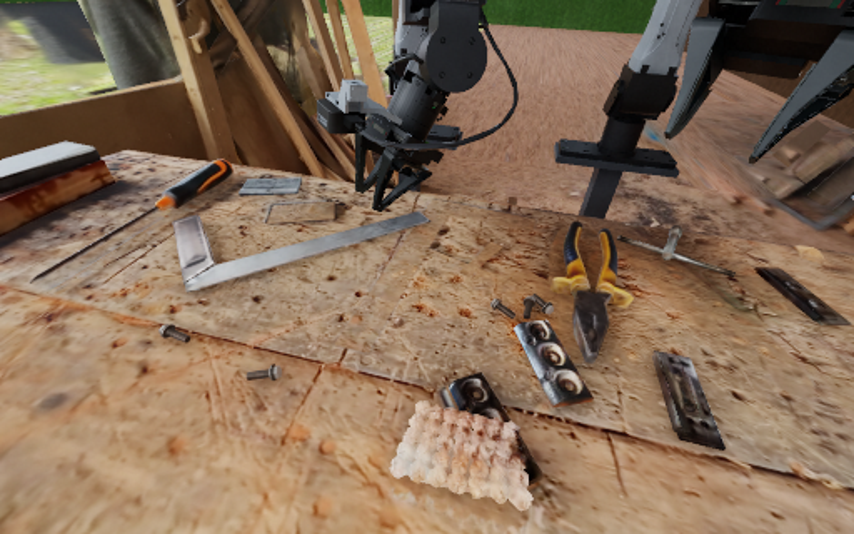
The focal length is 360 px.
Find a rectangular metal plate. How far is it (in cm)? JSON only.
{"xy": [813, 306], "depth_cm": 38.5}
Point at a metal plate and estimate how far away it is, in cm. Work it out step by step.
Location: (571, 387)
Edge pixels: (525, 322), (574, 403)
Size in pixels = √((574 − 525)² + (403 − 322)²) = 95 px
True size ≈ 8.4 cm
Depth = focal length × true size ÷ size in pixels = 360 × 8.4 ÷ 95 = 31.8 cm
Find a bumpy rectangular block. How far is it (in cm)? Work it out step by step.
Location: (427, 454)
Edge pixels: (403, 436), (525, 468)
Size in pixels = √((525 − 403)² + (468 − 436)²) = 126 px
True size ≈ 7.9 cm
Depth = focal length × true size ÷ size in pixels = 360 × 7.9 ÷ 126 = 22.6 cm
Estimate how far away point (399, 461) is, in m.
0.23
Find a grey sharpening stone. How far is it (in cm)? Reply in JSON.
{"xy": [54, 164], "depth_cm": 47.7}
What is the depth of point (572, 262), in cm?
39.5
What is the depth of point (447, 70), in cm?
32.4
